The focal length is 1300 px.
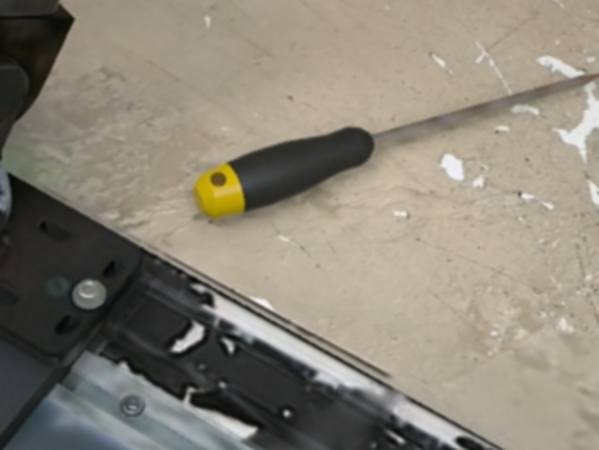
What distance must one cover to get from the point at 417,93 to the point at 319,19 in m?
0.075

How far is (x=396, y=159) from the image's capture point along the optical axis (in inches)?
26.89

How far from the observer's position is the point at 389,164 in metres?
0.681

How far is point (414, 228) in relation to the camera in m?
0.659

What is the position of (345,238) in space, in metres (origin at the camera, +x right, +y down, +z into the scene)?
(0.023, 0.007, 0.653)

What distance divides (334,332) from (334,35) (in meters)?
0.191

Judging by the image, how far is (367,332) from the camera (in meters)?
0.624

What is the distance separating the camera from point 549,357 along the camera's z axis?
2.040 feet

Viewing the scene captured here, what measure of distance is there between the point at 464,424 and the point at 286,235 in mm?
129

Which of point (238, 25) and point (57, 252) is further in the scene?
point (238, 25)

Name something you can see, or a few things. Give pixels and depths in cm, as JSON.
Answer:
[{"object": "screwdriver", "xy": [246, 181], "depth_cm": 63.5}]

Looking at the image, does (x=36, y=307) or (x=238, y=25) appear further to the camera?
(x=238, y=25)

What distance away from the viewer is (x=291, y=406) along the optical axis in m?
0.598

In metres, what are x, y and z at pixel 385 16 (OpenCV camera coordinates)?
(0.050, -0.120, 0.741)

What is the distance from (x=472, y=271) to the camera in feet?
2.121

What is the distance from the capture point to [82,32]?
720mm

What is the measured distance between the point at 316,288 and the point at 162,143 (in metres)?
0.117
